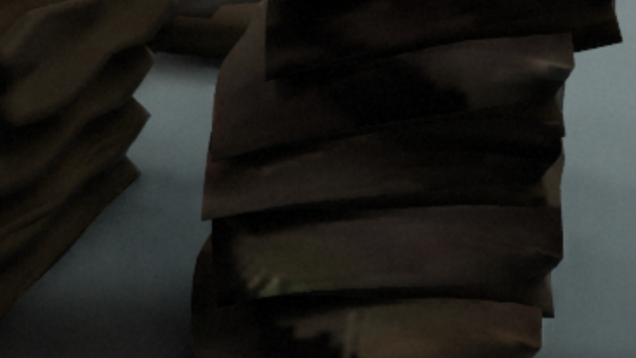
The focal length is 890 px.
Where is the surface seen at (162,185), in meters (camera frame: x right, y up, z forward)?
(-0.149, -0.006, 0.863)

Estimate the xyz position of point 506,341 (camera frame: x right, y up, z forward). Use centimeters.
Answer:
(12.6, -10.8, 59.0)

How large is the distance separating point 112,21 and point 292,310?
29.5 centimetres

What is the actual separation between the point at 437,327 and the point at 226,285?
146 millimetres

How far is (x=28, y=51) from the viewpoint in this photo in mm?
646

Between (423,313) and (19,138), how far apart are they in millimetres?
330

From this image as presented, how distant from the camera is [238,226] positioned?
25.59 inches

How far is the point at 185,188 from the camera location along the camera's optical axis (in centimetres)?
85.7

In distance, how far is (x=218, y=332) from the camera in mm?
640

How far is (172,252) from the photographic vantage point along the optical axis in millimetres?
776

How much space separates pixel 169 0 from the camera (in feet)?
2.69

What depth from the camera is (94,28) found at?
729 millimetres

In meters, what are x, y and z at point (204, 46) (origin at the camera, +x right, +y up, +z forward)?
(-0.134, 0.158, 1.061)

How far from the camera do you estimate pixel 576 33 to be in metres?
0.59

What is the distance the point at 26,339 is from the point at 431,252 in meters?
0.32

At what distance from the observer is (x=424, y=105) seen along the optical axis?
599mm
